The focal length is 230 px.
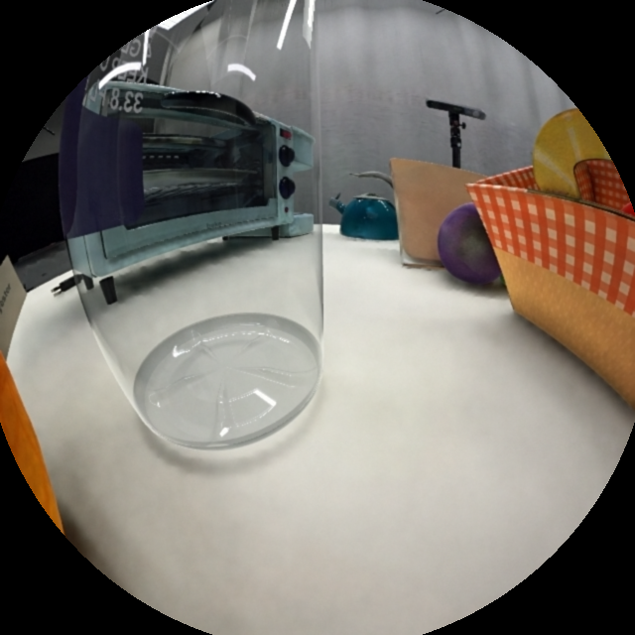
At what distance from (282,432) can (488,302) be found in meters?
0.172

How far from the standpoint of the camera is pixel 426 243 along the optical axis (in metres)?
0.218

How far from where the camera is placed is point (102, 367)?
0.257 ft

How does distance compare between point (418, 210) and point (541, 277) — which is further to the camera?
point (418, 210)

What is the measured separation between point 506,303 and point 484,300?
2.4 centimetres

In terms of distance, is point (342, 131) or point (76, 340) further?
point (342, 131)

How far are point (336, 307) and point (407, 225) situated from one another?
15.7cm

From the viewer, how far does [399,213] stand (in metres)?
0.233

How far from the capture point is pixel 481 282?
172 millimetres

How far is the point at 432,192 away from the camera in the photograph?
0.235 metres

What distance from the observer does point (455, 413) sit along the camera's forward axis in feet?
0.206

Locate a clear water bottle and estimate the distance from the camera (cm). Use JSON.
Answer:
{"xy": [236, 347], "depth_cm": 3.8}

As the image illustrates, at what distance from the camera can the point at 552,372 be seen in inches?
2.75

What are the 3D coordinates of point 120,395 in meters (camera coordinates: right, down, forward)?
(-0.080, 0.032, 0.066)

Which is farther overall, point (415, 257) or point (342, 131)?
point (342, 131)

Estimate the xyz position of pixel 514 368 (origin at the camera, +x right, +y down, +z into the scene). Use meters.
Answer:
(0.091, 0.024, 0.078)

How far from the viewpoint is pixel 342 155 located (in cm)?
88.6
